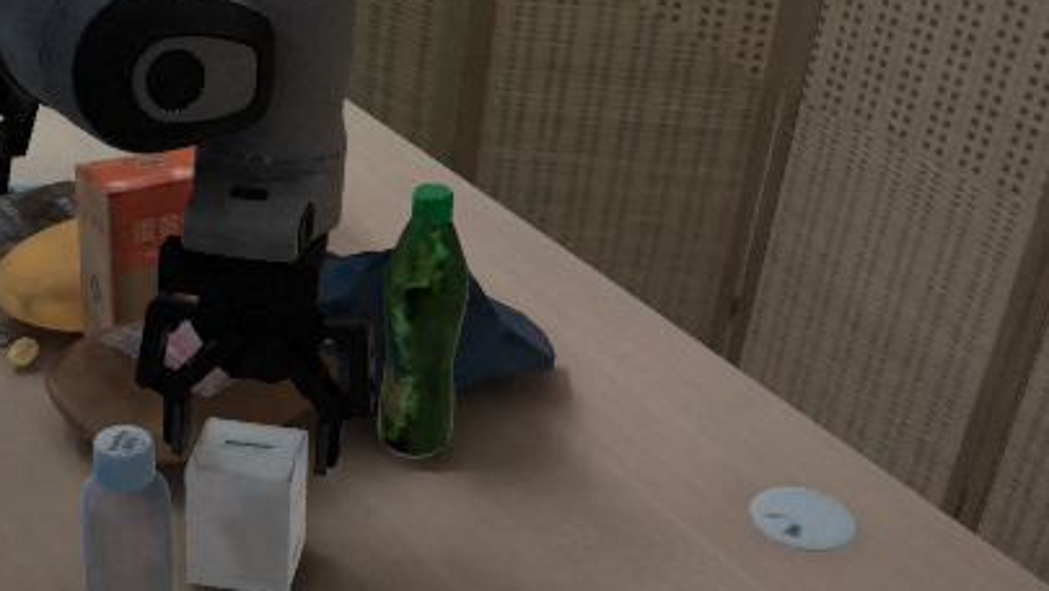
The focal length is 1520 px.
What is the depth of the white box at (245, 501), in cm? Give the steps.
True size ≈ 10.8 cm
Edge pixels: (243, 590), (248, 422)
Size in pixels = √((248 - 243)² + (590 - 422)²) = 168 px
Distance from the camera = focal length × true size / size in pixels = 1520 × 10.8 / 168 = 97.7 cm
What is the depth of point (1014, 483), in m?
1.946
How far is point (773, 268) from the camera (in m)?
2.289
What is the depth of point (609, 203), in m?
2.383
